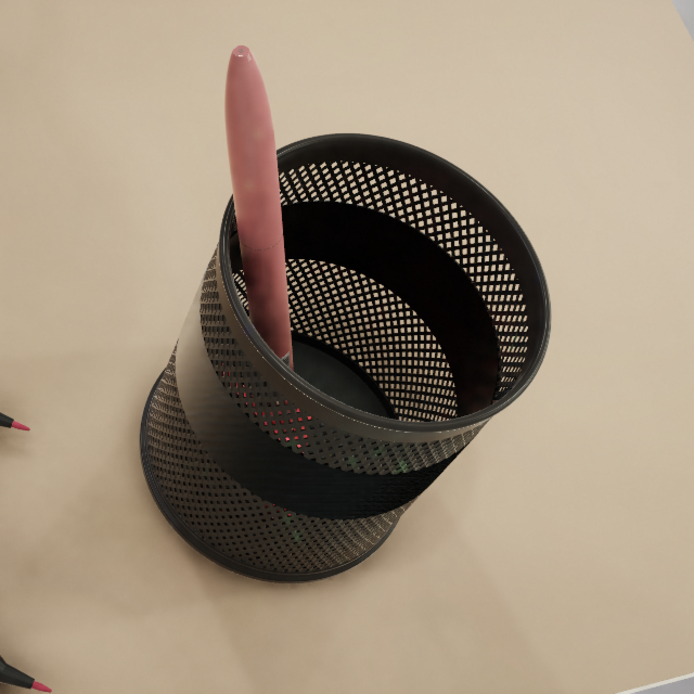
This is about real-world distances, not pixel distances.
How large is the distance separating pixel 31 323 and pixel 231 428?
0.098 meters

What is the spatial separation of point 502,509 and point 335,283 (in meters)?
0.089

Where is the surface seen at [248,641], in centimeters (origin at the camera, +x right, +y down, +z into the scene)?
(-2.7, 8.0, 33.2)

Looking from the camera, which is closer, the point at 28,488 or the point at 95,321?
the point at 28,488

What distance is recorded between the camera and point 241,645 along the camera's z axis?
13.02 inches

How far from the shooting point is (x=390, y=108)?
45.3cm

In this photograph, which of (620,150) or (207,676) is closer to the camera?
(207,676)

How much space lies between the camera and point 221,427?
0.295 m

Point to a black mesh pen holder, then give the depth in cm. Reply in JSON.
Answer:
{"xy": [223, 440], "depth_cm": 29.7}

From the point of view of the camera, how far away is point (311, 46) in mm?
456

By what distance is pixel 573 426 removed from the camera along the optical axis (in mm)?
405

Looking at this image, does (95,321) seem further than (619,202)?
No

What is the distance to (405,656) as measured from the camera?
1.131 feet

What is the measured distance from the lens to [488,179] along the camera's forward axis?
451 mm

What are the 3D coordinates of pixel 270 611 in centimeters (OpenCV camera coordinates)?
(-2.1, 7.3, 33.8)

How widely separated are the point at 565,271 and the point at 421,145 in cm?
7.0

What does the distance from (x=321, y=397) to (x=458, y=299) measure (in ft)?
0.276

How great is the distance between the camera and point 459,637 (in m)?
0.353
